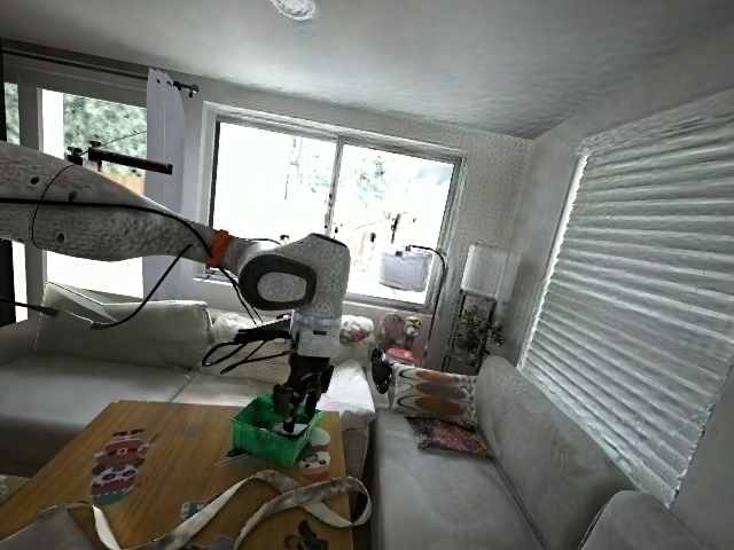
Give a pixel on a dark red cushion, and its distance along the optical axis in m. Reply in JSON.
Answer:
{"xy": [462, 442], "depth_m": 1.441}

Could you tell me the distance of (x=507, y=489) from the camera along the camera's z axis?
1273 millimetres

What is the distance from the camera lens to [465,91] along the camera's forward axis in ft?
5.24

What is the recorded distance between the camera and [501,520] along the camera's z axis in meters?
1.13

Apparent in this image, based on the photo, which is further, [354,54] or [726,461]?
[354,54]

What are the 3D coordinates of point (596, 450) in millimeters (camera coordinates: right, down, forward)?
(793, 607, 1050)

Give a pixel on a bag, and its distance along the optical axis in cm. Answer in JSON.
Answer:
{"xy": [182, 534], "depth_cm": 43.0}

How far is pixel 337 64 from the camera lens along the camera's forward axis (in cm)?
155.4

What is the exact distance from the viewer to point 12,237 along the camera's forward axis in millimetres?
334

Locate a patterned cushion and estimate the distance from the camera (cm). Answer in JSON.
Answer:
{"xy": [435, 392], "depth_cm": 166.6}

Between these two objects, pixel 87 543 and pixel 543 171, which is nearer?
pixel 87 543

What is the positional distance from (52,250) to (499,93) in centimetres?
184.0

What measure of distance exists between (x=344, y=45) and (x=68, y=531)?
68.14 inches

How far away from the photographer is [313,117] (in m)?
1.99

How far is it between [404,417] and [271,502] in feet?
4.15

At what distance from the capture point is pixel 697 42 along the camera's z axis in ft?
3.47

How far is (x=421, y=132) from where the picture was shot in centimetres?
202.0

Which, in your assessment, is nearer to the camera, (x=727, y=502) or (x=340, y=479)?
(x=340, y=479)

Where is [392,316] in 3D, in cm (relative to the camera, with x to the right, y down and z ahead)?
(18.6, 30.2, 219.6)

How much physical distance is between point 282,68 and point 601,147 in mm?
1667
